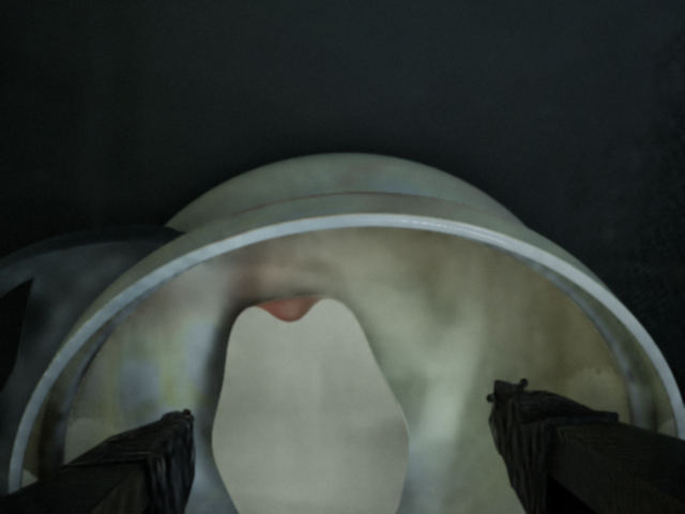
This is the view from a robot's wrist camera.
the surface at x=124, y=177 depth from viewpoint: 15.1 cm
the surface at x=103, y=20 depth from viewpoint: 13.7 cm
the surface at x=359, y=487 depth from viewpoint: 15.2 cm
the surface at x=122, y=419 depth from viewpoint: 16.0 cm
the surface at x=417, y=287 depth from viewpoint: 16.3 cm
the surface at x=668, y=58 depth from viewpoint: 14.7 cm
